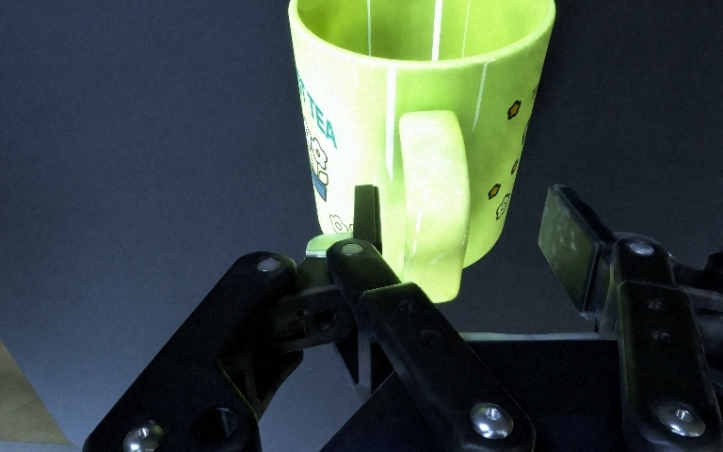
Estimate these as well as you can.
z offset pixel 234,282 from pixel 404,345: 0.9 inches.
which nearer pixel 61,93 or pixel 56,298: Pixel 61,93.
farther one between pixel 226,245 and pixel 110,37: Pixel 226,245.
pixel 646,170 / pixel 404,345 distance: 9.7 inches.
pixel 646,170 camera distance: 11.2 inches.
